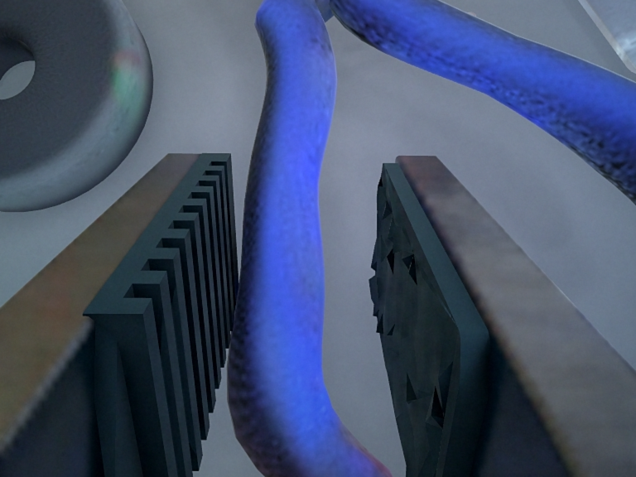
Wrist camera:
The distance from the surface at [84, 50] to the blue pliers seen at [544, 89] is 9.8cm.
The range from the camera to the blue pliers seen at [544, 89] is 7.6cm.
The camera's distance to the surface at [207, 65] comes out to 12.9cm.
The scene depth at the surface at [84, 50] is 11.5cm.
